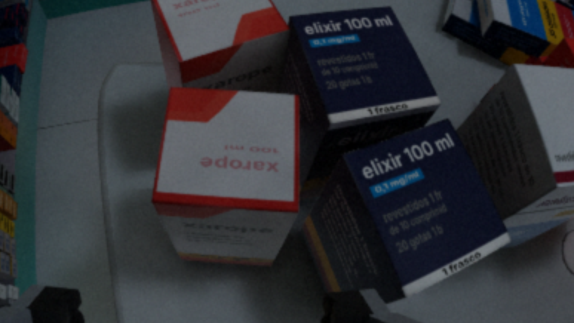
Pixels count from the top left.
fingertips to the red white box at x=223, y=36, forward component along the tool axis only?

10.7 centimetres.

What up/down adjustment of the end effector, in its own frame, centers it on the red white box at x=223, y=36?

Up 9.0 centimetres.

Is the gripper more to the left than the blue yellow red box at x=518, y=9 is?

Yep.

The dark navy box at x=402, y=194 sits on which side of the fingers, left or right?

Right.

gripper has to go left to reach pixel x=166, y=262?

Yep.

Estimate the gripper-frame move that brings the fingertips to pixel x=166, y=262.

Left 3.3 centimetres, down 5.1 centimetres, forward 15.3 centimetres.

